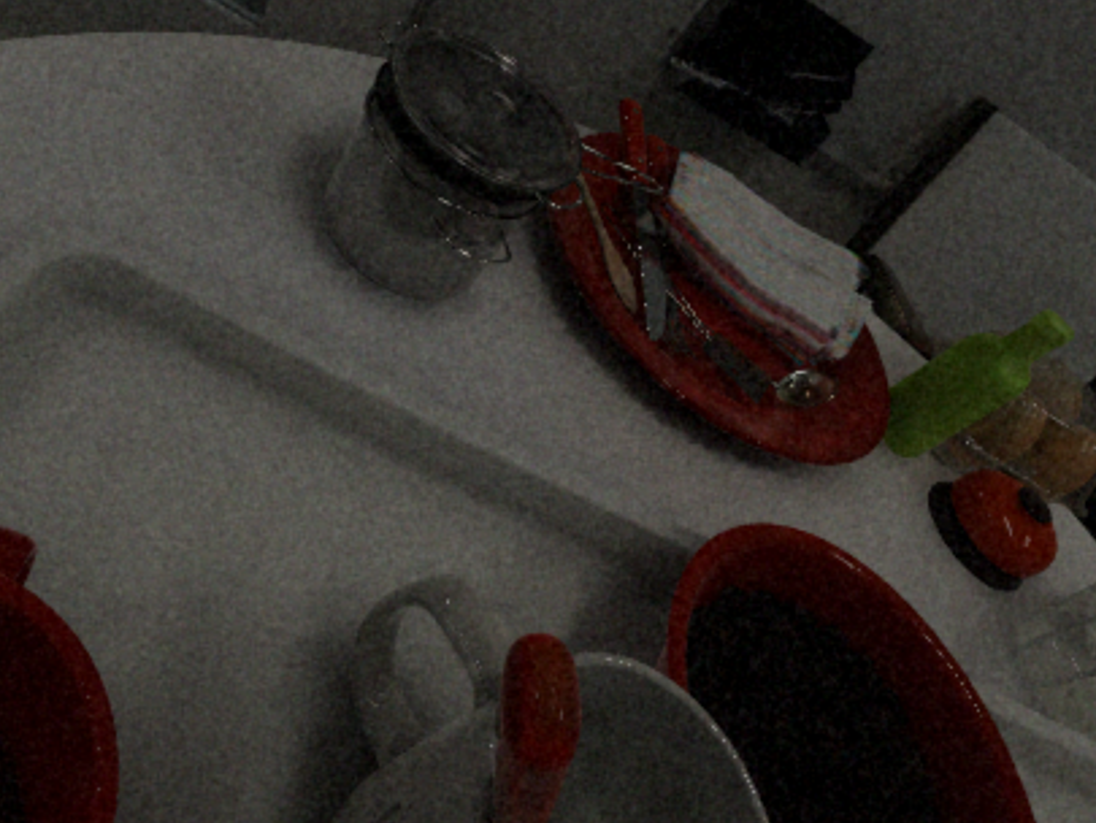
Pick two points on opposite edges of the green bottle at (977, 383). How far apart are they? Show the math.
Real size ~ 4.5 cm
Opposite edges: (952, 344), (994, 411)
Apparent size = sqrt((994 - 952)**2 + (411 - 344)**2) = 79 px
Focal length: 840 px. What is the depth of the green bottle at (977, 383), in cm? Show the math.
Distance = focal length * real size / apparent size = 840 * 4.5 / 79 = 47.8 cm
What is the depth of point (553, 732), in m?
0.109
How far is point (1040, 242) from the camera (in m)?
1.222
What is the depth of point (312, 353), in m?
0.320
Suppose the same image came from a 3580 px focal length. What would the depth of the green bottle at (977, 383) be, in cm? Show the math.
Distance = focal length * real size / apparent size = 3580 * 4.5 / 79 = 203.9 cm
